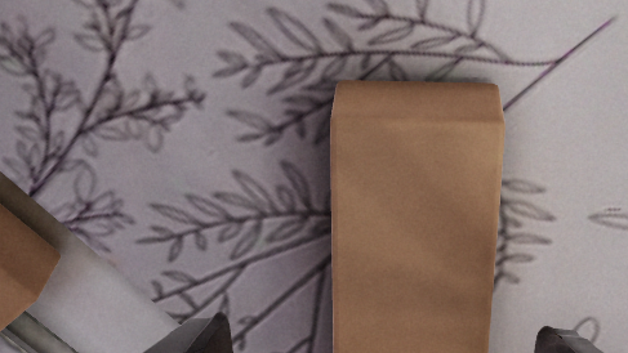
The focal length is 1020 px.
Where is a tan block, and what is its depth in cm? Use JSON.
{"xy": [415, 141], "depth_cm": 14.7}
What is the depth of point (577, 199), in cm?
16.7
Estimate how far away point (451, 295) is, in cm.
15.9
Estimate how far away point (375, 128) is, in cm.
14.7
